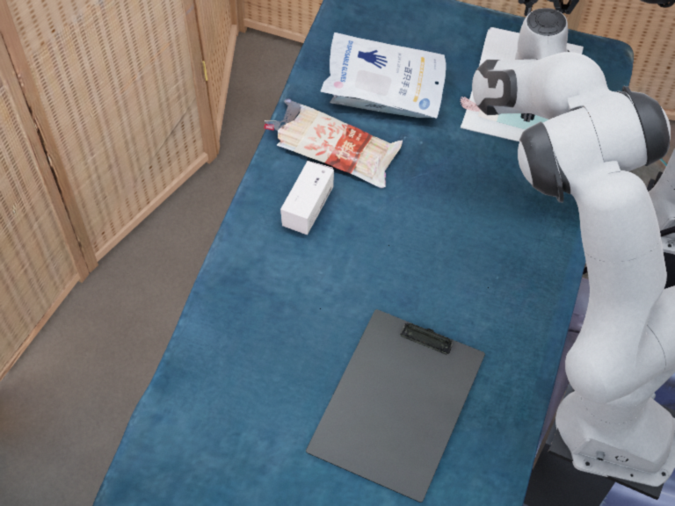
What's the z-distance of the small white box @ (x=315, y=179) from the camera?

About 7 feet from the camera.

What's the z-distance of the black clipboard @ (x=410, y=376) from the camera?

About 7 feet from the camera.

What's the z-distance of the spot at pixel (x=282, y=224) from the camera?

About 7 feet from the camera.

